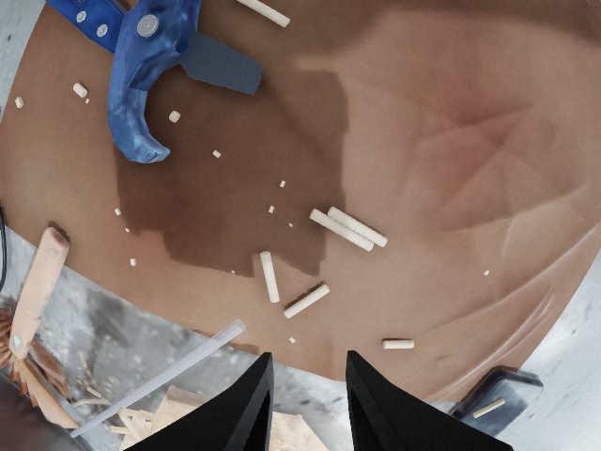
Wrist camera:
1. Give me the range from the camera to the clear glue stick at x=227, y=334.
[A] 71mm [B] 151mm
B
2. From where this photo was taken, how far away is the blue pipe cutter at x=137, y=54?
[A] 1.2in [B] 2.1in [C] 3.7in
C
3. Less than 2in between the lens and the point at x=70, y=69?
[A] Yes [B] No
B
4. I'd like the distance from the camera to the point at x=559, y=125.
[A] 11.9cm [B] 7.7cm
A
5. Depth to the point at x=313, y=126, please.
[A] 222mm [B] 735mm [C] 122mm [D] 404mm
C
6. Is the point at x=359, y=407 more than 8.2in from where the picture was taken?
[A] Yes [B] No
B
